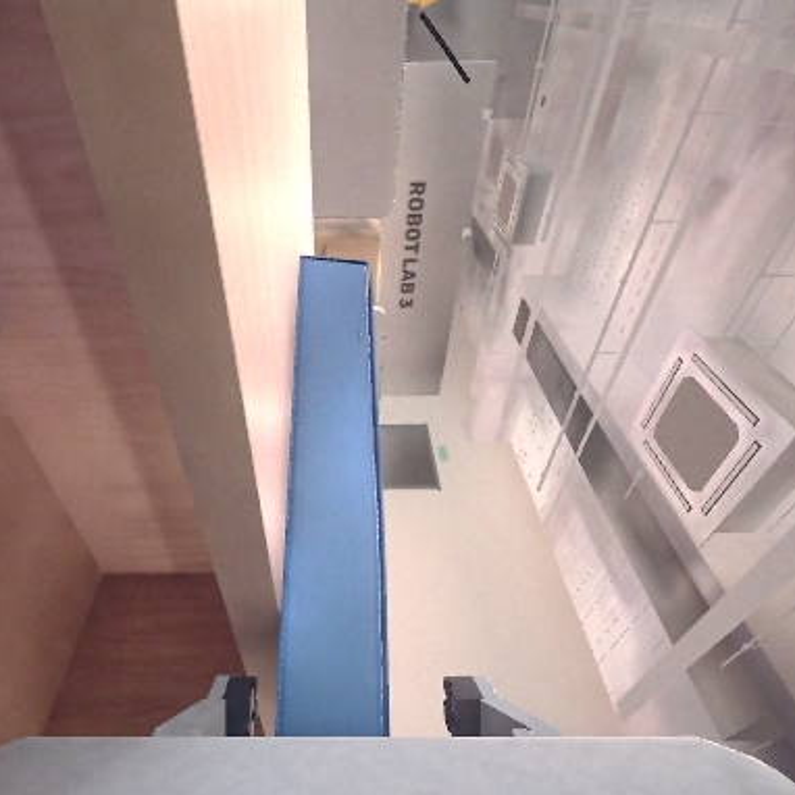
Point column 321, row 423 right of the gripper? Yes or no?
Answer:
No.
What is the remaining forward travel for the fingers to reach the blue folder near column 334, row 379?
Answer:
0.05 meters.
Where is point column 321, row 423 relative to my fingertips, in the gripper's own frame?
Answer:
Left 0.01 meters, up 0.10 meters and forward 0.03 meters.
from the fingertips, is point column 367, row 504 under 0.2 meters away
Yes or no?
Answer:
Yes.
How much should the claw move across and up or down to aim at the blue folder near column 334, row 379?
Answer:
Left 0.01 meters and up 0.12 meters.
